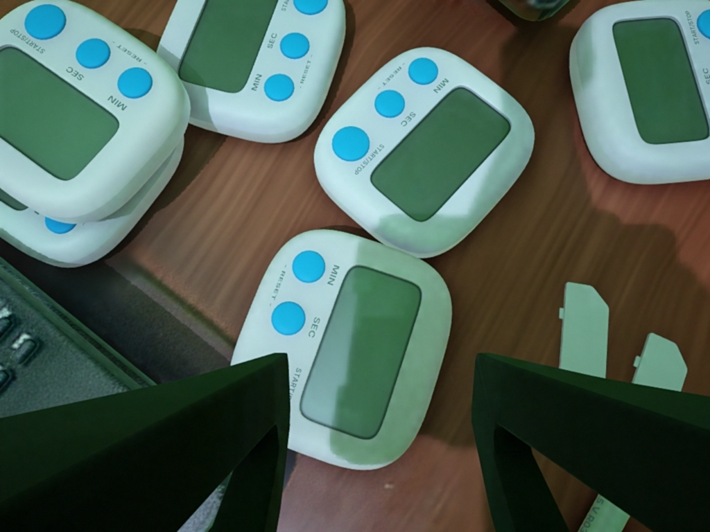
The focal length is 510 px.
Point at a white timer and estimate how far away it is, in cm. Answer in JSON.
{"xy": [351, 366], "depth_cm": 16.5}
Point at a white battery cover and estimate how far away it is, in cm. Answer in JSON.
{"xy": [584, 324], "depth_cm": 18.5}
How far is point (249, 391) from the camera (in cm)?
6.2
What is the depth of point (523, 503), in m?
0.074
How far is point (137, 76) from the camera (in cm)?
16.4
